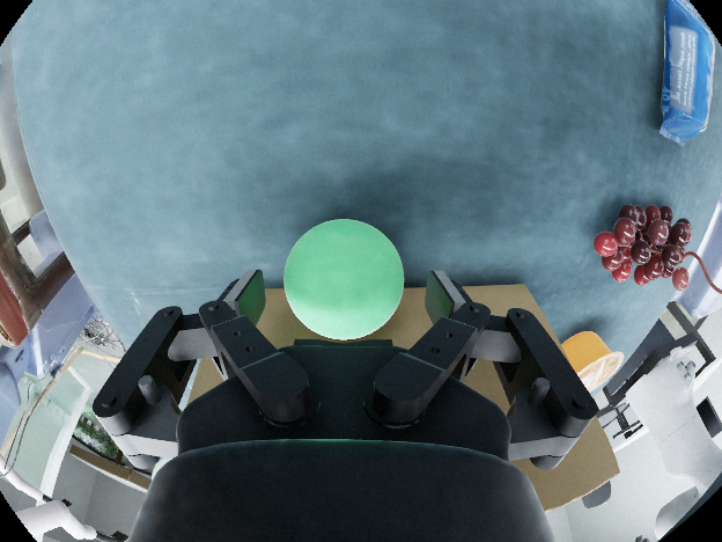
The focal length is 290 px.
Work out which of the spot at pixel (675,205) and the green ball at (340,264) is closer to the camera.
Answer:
green ball at (340,264)
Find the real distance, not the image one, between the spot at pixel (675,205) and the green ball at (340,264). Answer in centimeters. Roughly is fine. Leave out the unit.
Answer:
32
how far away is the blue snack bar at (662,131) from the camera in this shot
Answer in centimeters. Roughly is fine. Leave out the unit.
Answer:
11
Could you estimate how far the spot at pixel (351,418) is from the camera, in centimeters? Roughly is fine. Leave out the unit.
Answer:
6
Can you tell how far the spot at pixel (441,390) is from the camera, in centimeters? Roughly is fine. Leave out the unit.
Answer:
7
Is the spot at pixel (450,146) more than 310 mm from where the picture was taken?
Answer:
No
